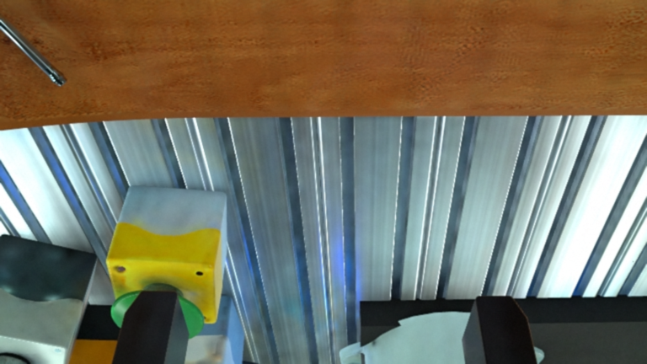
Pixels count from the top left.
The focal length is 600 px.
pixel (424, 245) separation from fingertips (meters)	0.370
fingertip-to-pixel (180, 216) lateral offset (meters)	left by 0.099
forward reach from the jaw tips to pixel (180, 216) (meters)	0.206
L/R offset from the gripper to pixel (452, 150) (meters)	right by 0.085
